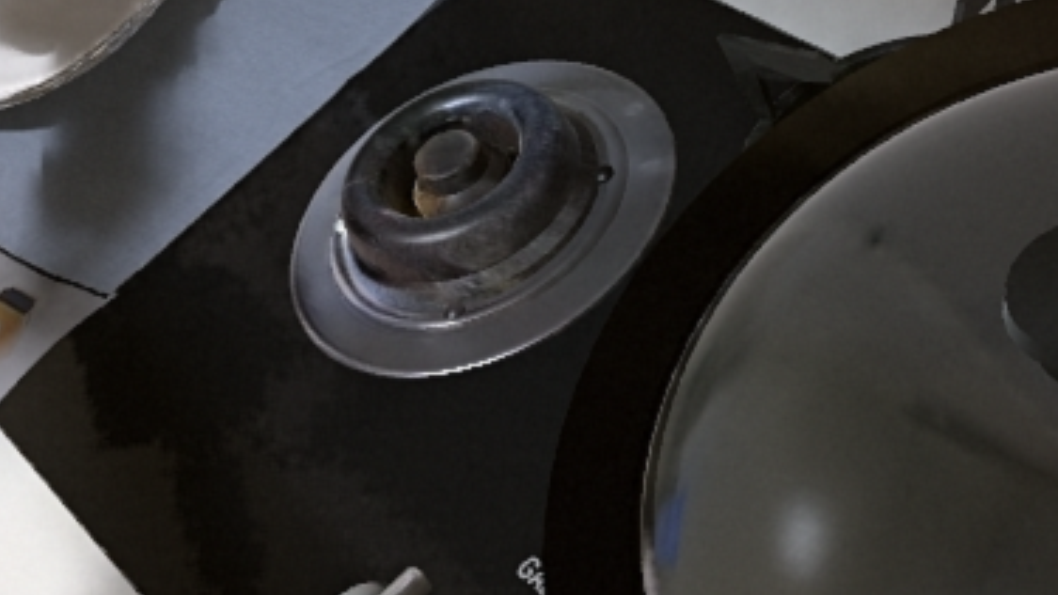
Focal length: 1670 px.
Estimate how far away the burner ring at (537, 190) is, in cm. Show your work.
True size: about 11.8 cm
Opposite edges: (350, 234), (571, 124)
Size in pixels = sqrt((571 - 350)^2 + (234 - 124)^2) = 247 px
Distance from the camera = focal length * true size / size in pixels = 1670 * 11.8 / 247 = 79.8 cm
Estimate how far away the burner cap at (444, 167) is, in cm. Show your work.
True size: about 3.5 cm
Opposite edges: (424, 188), (475, 138)
Size in pixels = sqrt((475 - 424)^2 + (188 - 138)^2) = 71 px
Distance from the camera = focal length * true size / size in pixels = 1670 * 3.5 / 71 = 82.3 cm
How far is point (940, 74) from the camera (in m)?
0.586
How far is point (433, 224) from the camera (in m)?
0.779
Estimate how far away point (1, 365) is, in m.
0.860
